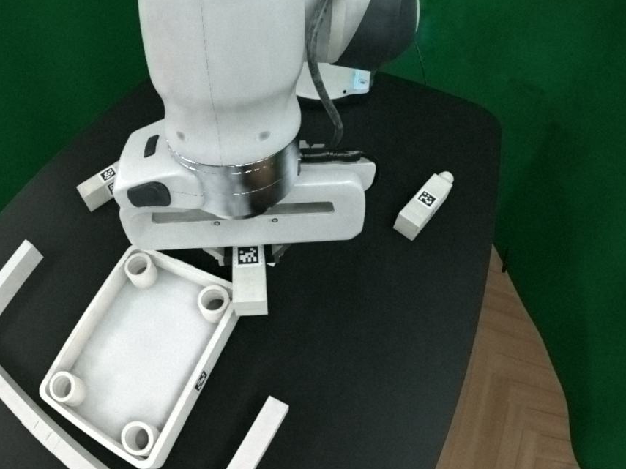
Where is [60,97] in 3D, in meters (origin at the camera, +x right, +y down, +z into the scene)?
(-0.975, -0.541, 1.119)

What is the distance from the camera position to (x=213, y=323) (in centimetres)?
36.9

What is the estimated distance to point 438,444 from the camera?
1.028 ft

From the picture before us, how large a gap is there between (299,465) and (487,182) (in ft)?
1.567

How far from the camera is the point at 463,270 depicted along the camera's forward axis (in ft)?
1.429

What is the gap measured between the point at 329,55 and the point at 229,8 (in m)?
0.118

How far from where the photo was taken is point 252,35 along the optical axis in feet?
0.463

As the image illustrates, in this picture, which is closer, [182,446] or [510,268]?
[182,446]

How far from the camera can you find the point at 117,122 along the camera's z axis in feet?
1.860

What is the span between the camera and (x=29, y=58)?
3.023 ft

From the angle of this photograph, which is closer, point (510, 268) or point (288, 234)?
point (288, 234)

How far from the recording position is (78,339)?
324 millimetres

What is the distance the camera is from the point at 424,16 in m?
0.881

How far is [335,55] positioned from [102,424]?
1.286ft

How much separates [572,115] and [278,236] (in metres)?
1.034

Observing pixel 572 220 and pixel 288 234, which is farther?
pixel 572 220

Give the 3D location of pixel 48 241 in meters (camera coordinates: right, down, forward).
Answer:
(-0.366, 0.008, 0.417)
